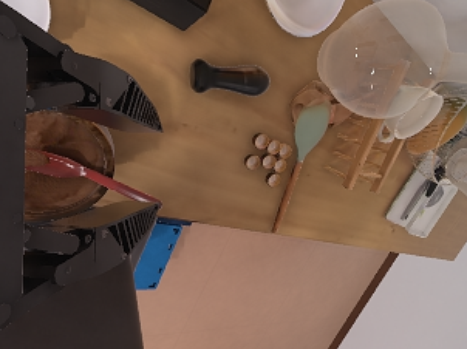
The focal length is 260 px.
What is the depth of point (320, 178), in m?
0.623
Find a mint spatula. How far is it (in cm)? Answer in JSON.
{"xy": [306, 119], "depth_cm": 52.1}
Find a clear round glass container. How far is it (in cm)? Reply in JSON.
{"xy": [413, 57], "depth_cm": 34.4}
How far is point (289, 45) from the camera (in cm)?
45.2
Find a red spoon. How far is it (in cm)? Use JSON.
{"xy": [71, 167], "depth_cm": 29.8}
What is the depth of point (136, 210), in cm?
14.9
